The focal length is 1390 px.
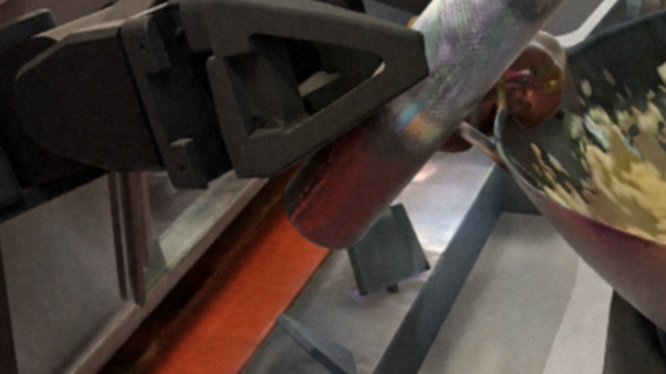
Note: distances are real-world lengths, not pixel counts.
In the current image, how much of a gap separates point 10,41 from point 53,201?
1.391m

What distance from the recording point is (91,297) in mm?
2103

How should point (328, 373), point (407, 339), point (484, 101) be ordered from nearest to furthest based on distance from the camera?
1. point (484, 101)
2. point (328, 373)
3. point (407, 339)

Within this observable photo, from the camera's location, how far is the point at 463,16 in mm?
430

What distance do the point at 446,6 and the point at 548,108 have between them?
1.055 feet

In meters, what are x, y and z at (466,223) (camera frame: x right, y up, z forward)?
(0.099, -0.027, 1.027)

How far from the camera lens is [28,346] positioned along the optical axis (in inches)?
75.66

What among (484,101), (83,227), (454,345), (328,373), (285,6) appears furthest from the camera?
(83,227)

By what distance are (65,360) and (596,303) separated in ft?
3.922

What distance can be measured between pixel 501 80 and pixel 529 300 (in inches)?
12.24

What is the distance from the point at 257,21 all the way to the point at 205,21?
2.0 cm

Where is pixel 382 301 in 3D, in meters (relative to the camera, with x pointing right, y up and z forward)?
(0.032, -0.074, 0.898)

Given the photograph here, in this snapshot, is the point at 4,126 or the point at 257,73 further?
the point at 4,126

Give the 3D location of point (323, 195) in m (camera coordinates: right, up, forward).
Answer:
(-0.004, -0.003, 0.499)

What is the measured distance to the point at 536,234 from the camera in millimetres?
1116

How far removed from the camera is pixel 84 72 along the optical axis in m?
0.528

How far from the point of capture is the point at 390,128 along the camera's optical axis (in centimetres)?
46.7

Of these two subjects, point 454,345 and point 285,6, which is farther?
point 454,345

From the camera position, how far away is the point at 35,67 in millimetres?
547

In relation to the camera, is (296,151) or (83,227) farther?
(83,227)

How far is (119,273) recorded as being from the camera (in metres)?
2.195

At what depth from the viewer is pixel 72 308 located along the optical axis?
2.042 meters
